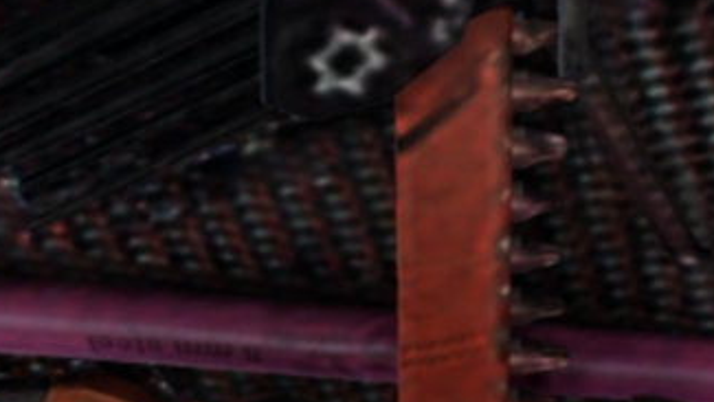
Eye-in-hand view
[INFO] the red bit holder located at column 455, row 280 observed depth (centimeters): 24
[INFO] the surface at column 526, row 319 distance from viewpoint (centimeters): 25
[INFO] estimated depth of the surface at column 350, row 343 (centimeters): 26
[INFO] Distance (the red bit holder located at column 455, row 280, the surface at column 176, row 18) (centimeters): 5
